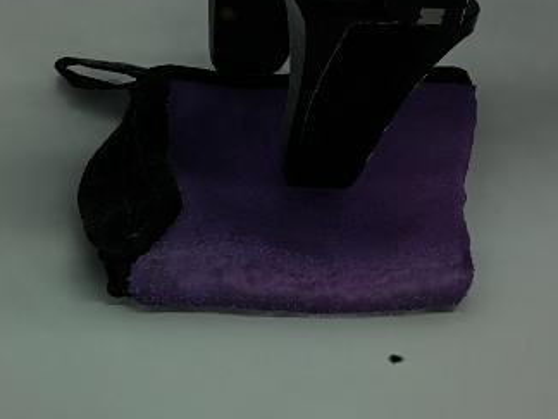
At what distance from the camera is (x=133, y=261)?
0.85m

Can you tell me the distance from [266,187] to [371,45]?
2.31 inches

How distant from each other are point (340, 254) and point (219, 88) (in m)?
0.09

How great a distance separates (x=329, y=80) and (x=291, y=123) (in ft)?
0.05

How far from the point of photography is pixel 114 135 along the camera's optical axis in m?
0.92

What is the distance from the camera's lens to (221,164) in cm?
89.2

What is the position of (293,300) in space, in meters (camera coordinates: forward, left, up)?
(0.854, -0.004, -0.026)

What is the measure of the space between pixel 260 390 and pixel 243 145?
0.329ft

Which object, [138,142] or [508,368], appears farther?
[138,142]

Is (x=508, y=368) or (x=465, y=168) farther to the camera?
(x=465, y=168)

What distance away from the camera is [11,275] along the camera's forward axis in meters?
0.87

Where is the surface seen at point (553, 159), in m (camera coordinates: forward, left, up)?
(0.928, -0.085, 0.015)

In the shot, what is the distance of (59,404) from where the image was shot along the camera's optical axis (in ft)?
2.69

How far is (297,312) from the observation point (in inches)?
33.79

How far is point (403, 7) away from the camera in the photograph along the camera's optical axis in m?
0.80

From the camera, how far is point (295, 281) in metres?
0.85

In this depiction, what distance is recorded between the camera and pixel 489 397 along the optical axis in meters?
0.83

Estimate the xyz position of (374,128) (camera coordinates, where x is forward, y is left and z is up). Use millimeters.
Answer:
(862, -27, 23)

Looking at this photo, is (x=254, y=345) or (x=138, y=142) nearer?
(x=254, y=345)

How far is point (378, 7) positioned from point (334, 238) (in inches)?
3.17

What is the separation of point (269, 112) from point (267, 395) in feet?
0.40
